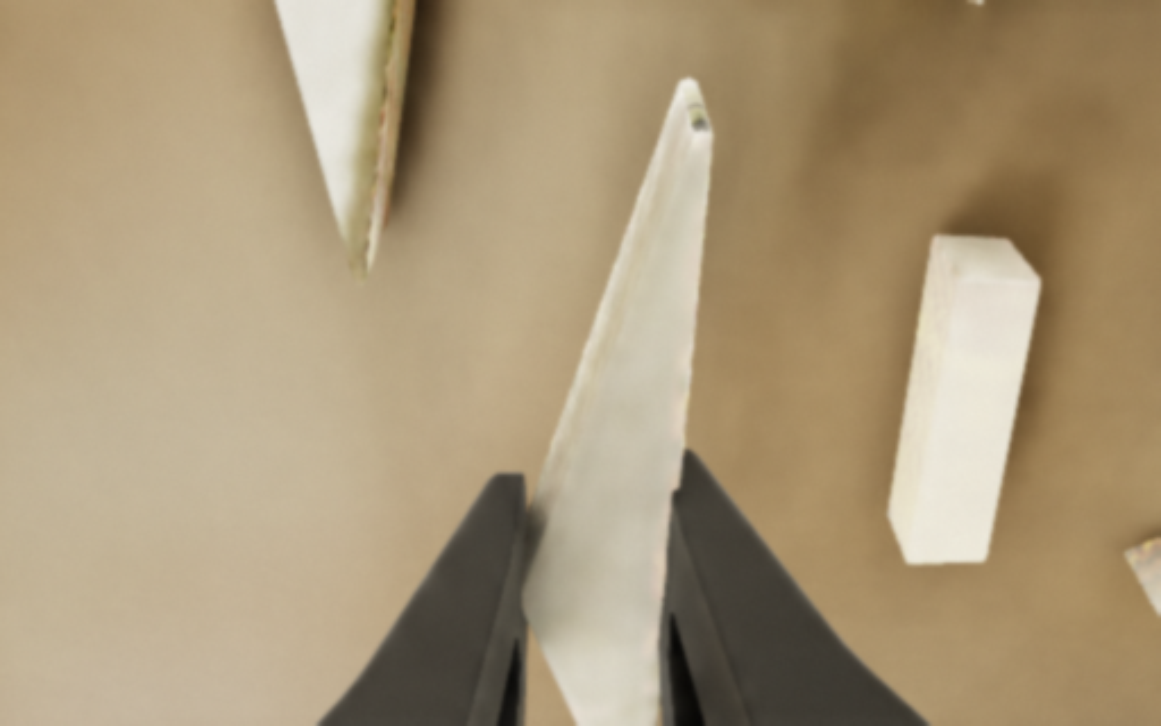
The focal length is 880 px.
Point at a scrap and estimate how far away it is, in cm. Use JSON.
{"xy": [937, 432], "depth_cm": 10.5}
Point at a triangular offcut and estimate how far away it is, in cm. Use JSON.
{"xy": [640, 441], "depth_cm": 6.9}
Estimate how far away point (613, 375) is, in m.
0.065
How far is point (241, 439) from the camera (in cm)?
12.2
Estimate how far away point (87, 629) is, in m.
0.150
